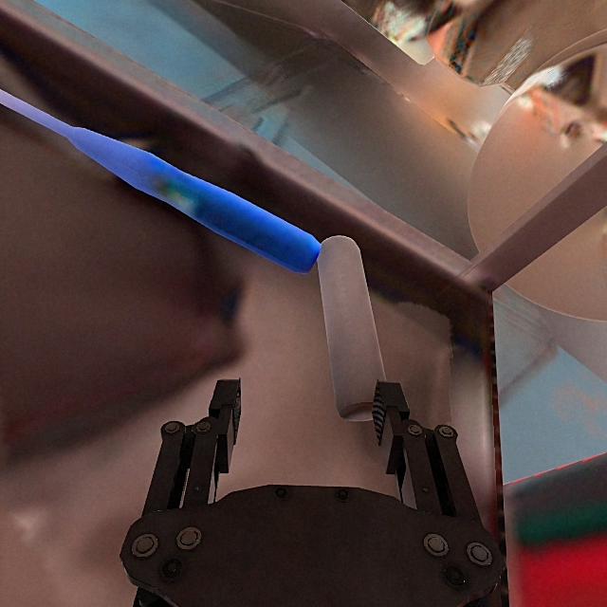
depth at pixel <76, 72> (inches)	13
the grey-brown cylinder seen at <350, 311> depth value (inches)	12
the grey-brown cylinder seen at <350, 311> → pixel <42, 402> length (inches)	7
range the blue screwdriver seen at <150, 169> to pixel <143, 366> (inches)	5
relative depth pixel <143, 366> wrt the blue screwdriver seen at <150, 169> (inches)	-2
